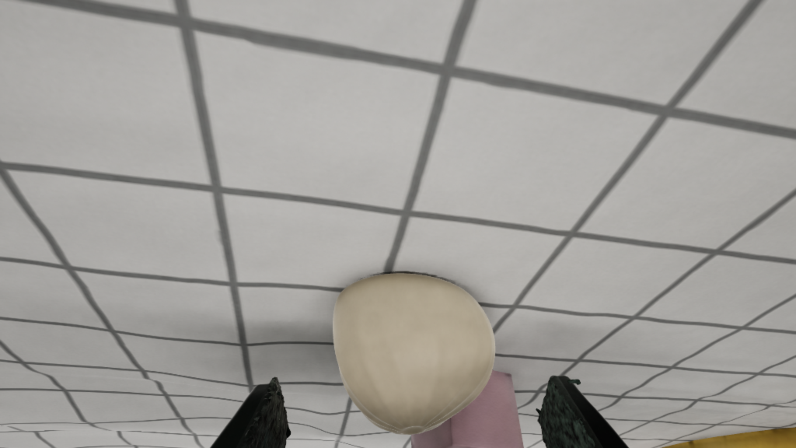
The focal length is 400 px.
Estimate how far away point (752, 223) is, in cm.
10.9
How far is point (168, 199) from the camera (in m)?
0.099
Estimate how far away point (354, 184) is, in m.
0.097
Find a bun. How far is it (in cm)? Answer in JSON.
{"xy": [385, 335], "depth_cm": 10.7}
